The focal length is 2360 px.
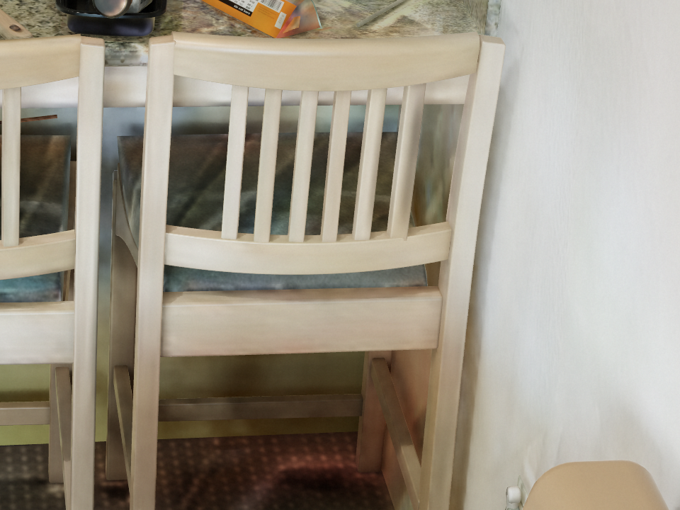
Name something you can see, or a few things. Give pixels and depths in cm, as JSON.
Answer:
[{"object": "wooden chair", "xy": [236, 220], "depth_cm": 321.4}]

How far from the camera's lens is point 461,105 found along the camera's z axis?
342.0 centimetres

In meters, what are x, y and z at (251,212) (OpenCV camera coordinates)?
(-0.130, -0.063, 3.471)

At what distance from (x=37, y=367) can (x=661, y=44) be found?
166.9 centimetres

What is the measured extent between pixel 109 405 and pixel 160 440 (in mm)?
214

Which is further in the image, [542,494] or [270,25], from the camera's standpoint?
[270,25]

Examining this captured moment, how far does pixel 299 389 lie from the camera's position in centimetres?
407.7

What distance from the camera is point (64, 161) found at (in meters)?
3.614

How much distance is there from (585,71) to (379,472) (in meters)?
1.321

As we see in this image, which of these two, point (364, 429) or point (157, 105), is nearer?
point (157, 105)

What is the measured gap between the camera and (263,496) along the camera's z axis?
3.951 metres

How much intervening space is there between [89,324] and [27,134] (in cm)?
57.9

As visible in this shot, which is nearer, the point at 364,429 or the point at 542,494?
the point at 542,494

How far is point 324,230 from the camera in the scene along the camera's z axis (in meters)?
3.233

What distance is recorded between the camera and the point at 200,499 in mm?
3929

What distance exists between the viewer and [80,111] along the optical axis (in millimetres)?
3080

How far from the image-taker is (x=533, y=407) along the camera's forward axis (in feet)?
10.345

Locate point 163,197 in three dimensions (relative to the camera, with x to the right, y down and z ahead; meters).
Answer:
(-0.238, -0.077, 3.193)
